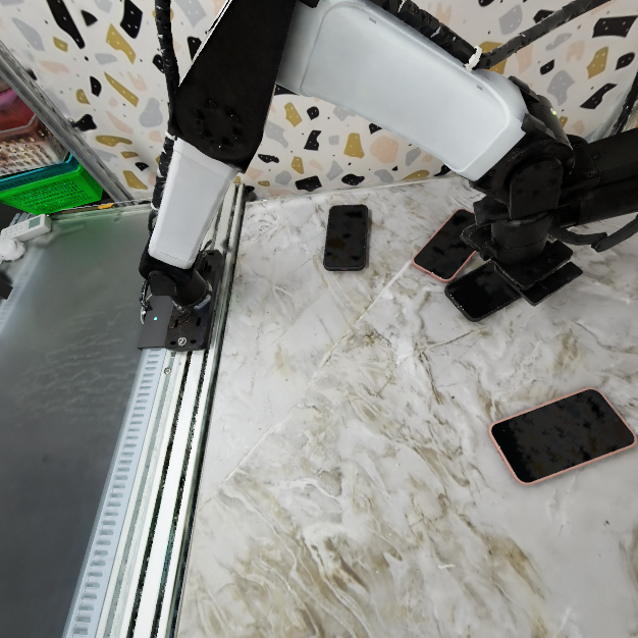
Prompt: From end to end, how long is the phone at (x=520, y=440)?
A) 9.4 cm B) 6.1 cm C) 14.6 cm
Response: C) 14.6 cm

